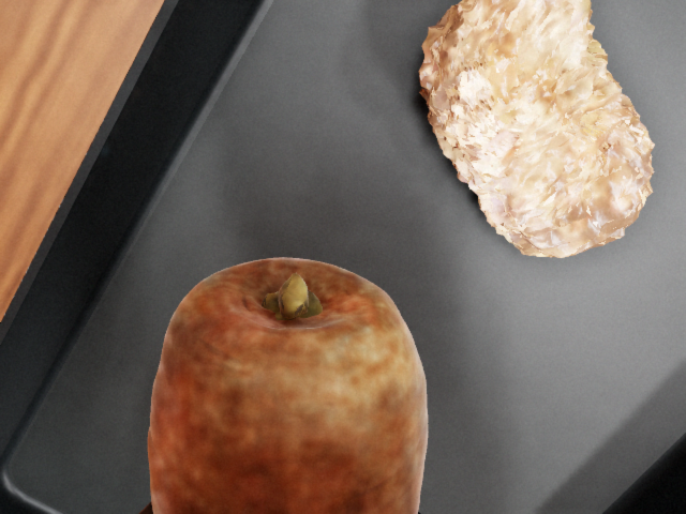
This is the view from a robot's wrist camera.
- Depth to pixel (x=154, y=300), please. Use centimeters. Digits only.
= 19.7
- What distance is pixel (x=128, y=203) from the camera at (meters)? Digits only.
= 0.175
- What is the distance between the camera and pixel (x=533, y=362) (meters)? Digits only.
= 0.198
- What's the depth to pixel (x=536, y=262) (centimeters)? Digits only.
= 18.7
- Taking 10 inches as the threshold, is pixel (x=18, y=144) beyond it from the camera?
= nope
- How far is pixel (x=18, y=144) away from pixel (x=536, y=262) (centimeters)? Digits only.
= 14.2
